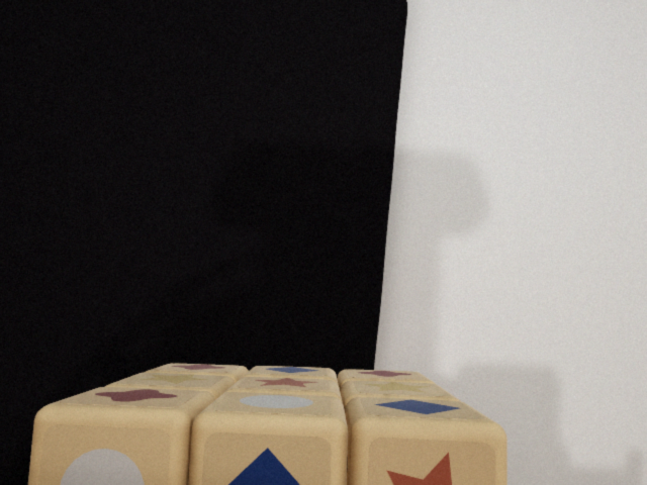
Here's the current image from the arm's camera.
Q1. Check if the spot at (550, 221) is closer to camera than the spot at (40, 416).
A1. nope

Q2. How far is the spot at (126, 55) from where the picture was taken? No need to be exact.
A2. 18 cm

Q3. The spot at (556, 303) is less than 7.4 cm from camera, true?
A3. nope

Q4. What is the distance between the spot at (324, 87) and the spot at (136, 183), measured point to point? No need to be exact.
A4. 7 cm

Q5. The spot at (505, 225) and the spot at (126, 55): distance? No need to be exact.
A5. 13 cm

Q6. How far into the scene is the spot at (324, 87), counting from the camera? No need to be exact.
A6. 17 cm

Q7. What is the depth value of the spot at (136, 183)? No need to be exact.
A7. 17 cm

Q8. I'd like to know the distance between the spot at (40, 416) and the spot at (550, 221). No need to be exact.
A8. 15 cm

